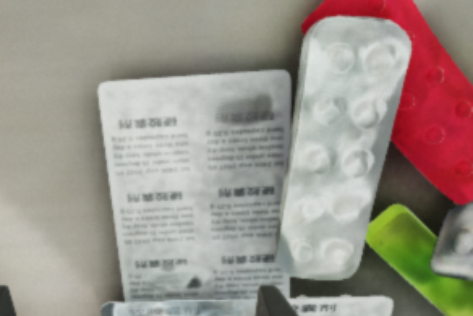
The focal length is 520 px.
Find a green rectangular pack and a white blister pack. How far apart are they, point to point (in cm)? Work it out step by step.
Green rectangular pack: pixel (384, 234), depth: about 17.6 cm
White blister pack: pixel (329, 227), depth: about 17.1 cm
Difference in the image plane: about 2.1 cm
Depth difference = 17.6 - 17.1 = 0.5 cm
Distance = sqrt(difference in the image plane^2 + depth difference^2) = sqrt(2.1^2 + 0.5^2) = 2.2 cm
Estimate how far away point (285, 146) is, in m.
0.168
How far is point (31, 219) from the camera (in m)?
0.188
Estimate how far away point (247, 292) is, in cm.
18.8
